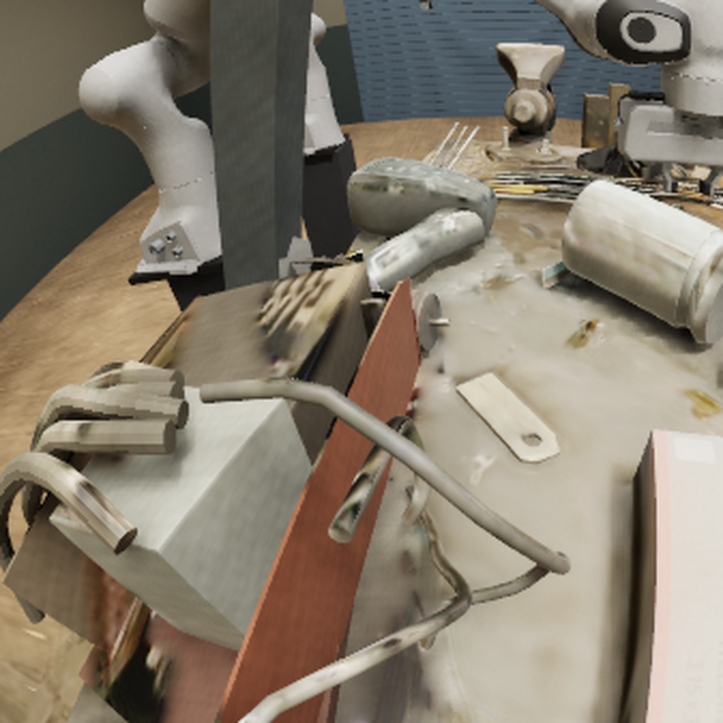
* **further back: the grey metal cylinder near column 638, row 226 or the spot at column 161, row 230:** the spot at column 161, row 230
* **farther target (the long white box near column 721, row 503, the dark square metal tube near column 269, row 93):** the dark square metal tube
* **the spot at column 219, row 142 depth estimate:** 39.2 centimeters
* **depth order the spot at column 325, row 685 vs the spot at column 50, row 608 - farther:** the spot at column 50, row 608
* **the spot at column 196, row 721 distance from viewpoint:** 21.4 centimeters
